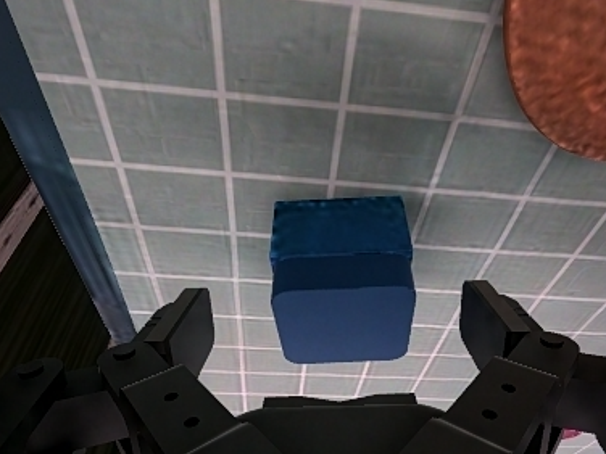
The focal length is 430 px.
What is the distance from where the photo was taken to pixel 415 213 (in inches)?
8.60

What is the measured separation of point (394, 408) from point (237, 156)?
14.3 cm

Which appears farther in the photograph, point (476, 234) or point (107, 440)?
point (476, 234)

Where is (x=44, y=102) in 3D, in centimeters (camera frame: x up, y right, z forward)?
(4.9, -10.2, 18.4)

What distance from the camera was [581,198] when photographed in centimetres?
20.9

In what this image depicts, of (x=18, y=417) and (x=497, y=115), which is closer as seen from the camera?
(x=18, y=417)

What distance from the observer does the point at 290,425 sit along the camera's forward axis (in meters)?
0.08

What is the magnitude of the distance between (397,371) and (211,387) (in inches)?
6.06

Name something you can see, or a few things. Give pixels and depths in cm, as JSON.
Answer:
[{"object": "blue box", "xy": [318, 245], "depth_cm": 19.1}]

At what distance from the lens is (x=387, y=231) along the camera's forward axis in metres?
0.19

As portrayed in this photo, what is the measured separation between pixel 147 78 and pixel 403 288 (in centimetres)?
12.9

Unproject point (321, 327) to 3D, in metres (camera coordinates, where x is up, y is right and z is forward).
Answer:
(-0.046, 0.009, 0.194)

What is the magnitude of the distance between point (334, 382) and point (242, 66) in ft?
0.87

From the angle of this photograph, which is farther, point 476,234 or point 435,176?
point 476,234

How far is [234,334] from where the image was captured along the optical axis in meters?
0.30

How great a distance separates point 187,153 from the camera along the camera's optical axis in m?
0.20

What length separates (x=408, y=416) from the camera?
0.255ft

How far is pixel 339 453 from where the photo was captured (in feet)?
0.23
